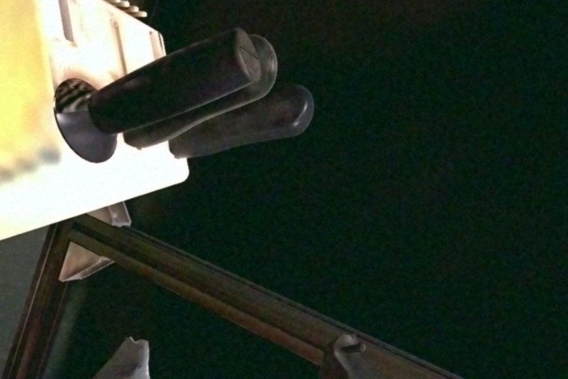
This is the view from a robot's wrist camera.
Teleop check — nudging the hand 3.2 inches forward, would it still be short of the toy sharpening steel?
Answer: nope
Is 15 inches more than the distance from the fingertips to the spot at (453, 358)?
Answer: yep
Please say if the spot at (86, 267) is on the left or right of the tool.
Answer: left
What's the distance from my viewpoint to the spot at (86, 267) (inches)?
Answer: 12.5 inches
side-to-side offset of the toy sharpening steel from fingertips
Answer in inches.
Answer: left 0.4 inches
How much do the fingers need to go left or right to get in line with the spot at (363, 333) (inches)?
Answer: right 2.8 inches
